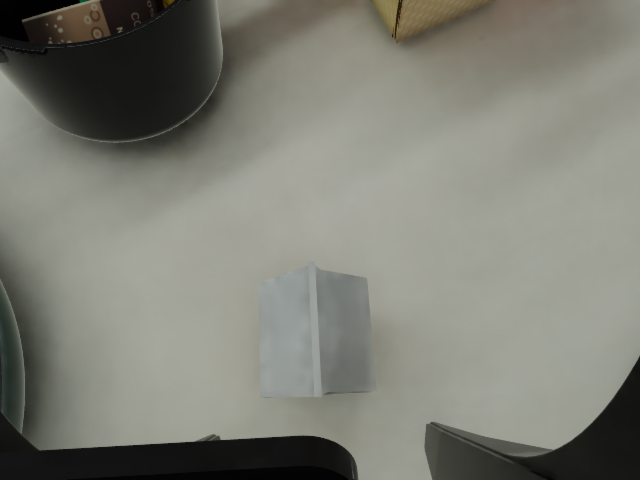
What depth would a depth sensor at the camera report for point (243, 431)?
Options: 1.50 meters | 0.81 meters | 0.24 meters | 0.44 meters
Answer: 0.24 meters
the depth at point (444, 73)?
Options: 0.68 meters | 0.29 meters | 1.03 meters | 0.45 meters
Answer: 0.29 meters
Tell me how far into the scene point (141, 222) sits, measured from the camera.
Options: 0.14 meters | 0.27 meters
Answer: 0.27 meters
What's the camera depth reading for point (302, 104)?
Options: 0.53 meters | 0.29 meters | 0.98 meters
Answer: 0.29 meters
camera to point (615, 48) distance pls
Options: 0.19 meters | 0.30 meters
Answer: 0.30 meters
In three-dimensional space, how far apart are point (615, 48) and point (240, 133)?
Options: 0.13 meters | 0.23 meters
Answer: 0.23 meters
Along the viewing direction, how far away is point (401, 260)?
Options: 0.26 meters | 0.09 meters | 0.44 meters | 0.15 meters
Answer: 0.26 meters
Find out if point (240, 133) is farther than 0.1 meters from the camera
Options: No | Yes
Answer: Yes
